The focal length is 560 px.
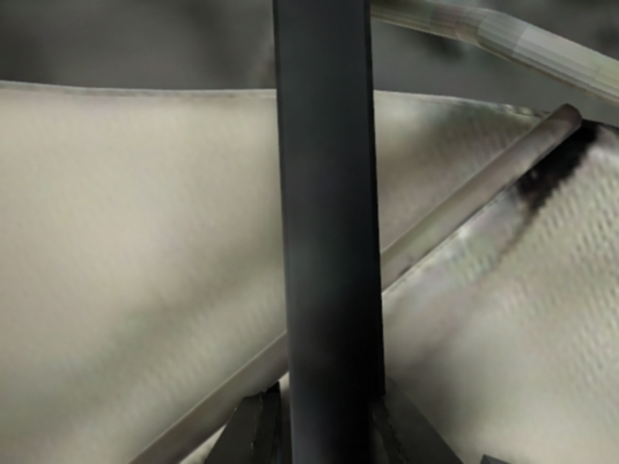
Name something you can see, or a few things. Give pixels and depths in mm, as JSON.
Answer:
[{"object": "long thin rod", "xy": [557, 130], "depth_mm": 103}, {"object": "long curved cord", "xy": [580, 65], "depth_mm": 92}]

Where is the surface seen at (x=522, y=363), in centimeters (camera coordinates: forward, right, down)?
(10.9, 4.1, 2.6)

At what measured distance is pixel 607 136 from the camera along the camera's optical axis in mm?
108

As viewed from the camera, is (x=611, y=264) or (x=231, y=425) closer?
(x=231, y=425)

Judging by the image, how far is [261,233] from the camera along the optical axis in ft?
0.340

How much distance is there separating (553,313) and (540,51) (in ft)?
0.161

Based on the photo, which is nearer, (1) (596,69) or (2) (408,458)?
(2) (408,458)

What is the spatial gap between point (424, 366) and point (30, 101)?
8.6 centimetres

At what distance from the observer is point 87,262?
0.332 feet

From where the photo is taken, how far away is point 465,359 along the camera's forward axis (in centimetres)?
10.8

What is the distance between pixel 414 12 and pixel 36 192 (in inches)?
3.41

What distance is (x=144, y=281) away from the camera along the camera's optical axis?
0.335ft

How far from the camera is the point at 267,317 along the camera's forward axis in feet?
0.343

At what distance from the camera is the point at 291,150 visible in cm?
8.8

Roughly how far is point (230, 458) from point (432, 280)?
0.052 meters

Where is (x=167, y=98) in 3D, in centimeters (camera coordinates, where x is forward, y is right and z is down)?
(10.1, -2.5, -2.4)

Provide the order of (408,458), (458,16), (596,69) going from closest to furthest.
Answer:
(408,458)
(596,69)
(458,16)

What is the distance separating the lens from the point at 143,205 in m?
0.102
